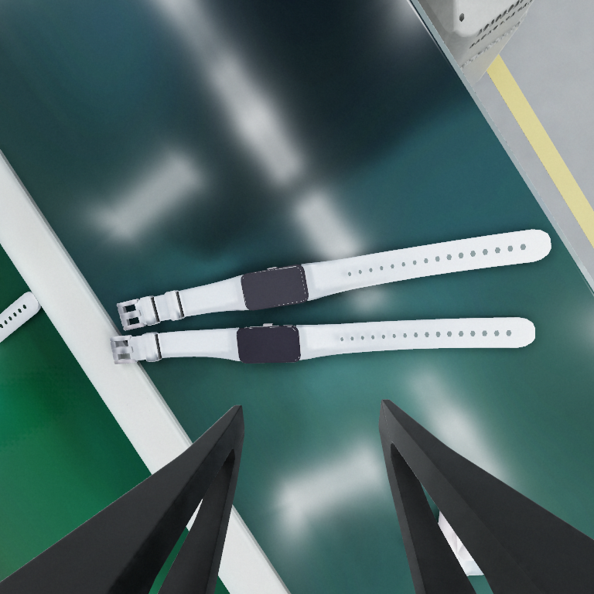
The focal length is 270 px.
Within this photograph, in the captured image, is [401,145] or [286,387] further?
[286,387]

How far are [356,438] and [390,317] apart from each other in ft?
0.280

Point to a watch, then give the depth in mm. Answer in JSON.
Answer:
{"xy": [381, 264], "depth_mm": 162}

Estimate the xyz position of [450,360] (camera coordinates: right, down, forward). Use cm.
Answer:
(9.4, 3.9, 16.7)

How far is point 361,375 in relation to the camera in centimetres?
17.7

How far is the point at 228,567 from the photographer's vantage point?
0.689 ft

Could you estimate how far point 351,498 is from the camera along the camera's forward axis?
7.44 inches

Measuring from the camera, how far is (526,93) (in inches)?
31.70

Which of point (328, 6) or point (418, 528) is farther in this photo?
point (328, 6)

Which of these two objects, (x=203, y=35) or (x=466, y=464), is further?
(x=203, y=35)

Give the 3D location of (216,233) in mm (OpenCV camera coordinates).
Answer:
(-53, -43, 182)

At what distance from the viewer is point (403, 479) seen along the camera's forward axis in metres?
0.086

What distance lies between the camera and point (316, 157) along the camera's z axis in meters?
0.166

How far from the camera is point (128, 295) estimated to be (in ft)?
0.653

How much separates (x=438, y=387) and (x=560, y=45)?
3.894 ft

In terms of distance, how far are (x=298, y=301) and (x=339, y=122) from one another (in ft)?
0.356

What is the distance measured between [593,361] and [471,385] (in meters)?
0.065

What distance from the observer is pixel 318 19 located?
0.513 feet
